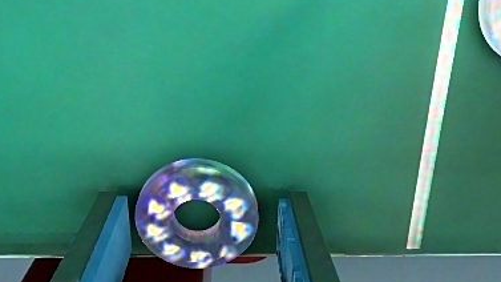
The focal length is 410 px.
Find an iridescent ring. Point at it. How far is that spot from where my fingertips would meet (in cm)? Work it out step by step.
Where the fingertips would meet: pixel (203, 223), depth ≈ 13.3 cm
Iridescent ring: pixel (170, 238), depth ≈ 13.7 cm
Forward = object depth - fingertip depth = 13.7 - 13.3 = 0.4 cm
Right of the fingertips ≈ -1.1 cm
Down from the fingertips ≈ 0.7 cm
Straight-line distance = sqrt(forward^2 + right^2 + down^2) = sqrt(0.4^2 + (-1.1)^2 + 0.7^2) = 1.4 cm
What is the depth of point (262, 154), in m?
0.13
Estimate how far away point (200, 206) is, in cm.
14.0
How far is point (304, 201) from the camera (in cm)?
12.4
